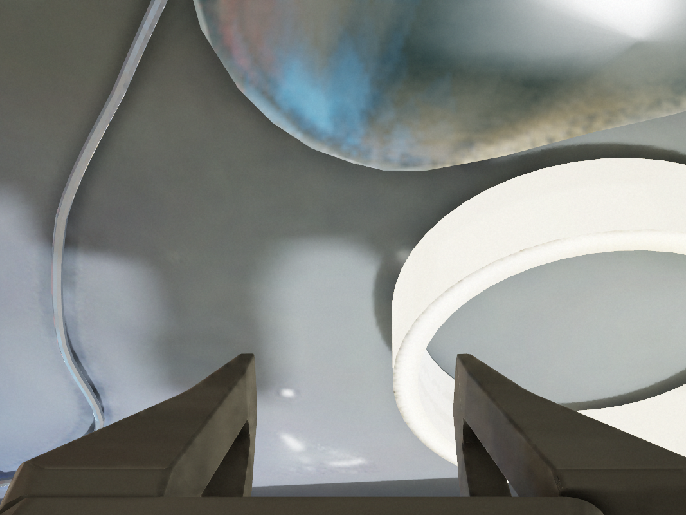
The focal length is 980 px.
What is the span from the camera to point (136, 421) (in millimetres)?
138

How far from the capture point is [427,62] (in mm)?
134

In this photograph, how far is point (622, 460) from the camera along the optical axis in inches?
4.72

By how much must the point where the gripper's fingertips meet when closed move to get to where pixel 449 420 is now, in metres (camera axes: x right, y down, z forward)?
(0.022, 0.013, 0.033)

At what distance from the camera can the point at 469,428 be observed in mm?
180

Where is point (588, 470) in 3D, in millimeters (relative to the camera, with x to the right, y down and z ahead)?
(29, 25, 116)

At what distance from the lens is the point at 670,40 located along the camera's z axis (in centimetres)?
12.8

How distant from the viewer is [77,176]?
0.628 ft

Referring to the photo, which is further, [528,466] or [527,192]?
[527,192]

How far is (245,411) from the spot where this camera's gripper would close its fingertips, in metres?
0.027

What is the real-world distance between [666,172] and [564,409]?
0.062 m

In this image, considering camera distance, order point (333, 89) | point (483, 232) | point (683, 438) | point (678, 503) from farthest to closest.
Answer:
point (683, 438)
point (483, 232)
point (333, 89)
point (678, 503)

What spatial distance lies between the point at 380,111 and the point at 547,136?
2.5 centimetres

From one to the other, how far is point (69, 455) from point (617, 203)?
0.350 feet

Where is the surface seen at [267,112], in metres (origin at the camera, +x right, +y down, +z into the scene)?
(-0.013, -0.024, 0.162)

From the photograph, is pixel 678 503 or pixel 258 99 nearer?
pixel 678 503

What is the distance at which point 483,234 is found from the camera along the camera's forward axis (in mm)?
187

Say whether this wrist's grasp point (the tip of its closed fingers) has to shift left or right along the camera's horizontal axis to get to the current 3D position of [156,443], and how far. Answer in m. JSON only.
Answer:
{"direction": "left", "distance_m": 0.027}

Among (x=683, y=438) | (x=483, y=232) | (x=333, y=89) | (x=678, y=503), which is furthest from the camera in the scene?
(x=683, y=438)

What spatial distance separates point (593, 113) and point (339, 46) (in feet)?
0.122

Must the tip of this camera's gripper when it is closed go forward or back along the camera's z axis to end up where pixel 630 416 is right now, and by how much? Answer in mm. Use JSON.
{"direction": "forward", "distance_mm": 47}

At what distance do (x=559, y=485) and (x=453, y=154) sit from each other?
2.17 inches

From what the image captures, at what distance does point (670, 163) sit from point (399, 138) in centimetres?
6.7

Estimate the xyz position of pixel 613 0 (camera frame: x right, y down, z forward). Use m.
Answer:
(0.034, -0.032, 0.124)

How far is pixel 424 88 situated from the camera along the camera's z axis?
13.8 cm

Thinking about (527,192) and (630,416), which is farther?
(630,416)

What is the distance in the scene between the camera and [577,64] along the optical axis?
13.1 cm
